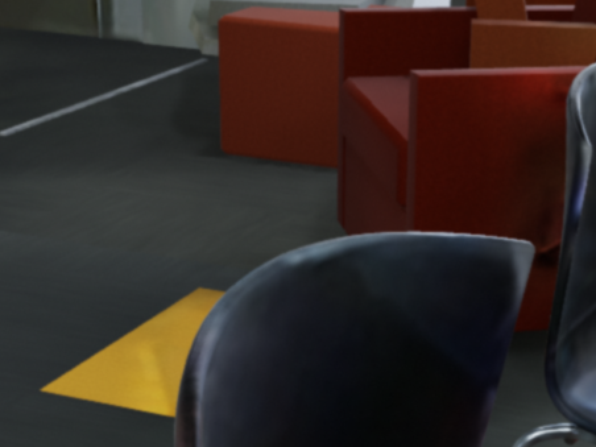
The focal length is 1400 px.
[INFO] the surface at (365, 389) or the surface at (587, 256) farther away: The surface at (587, 256)
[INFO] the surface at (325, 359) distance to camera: 97.5 cm
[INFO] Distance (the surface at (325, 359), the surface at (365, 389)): 5.8 cm
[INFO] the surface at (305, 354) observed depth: 95.4 cm
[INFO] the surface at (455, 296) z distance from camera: 105.7 cm
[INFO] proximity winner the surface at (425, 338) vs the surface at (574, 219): The surface at (425, 338)
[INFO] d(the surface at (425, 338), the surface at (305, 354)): 13.2 cm
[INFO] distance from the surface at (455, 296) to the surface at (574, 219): 39.2 cm
